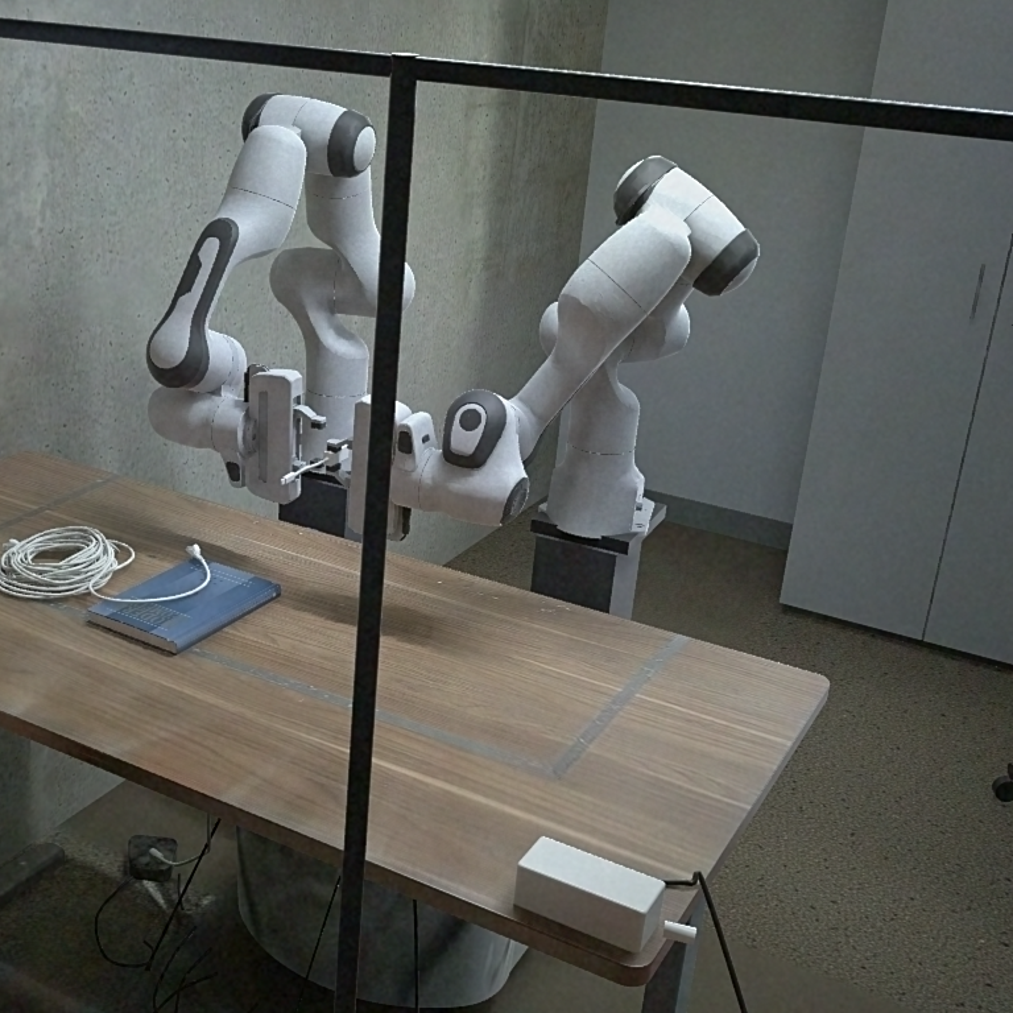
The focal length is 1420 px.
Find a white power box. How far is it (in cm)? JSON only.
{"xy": [602, 893], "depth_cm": 138.2}
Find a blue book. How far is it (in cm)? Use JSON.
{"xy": [193, 612], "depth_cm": 197.6}
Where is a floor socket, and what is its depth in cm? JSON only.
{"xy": [147, 871], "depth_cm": 281.4}
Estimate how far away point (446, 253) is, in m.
3.87
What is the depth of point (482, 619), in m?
2.05
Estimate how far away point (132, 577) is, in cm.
212.7
